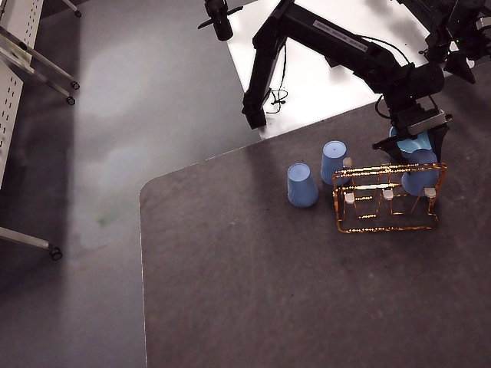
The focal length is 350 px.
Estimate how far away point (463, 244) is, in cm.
80.7
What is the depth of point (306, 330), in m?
0.786
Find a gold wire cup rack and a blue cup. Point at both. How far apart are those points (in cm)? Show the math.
Gold wire cup rack: at (434, 195), depth ~ 73.5 cm
Blue cup: at (300, 180), depth ~ 87.7 cm
Difference in the image plane ~ 25.8 cm
Depth difference = 87.7 - 73.5 = 14.2 cm
Distance = sqrt(difference in the image plane**2 + depth difference**2) = sqrt(25.8**2 + 14.2**2) = 29.4 cm
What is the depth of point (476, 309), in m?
0.731
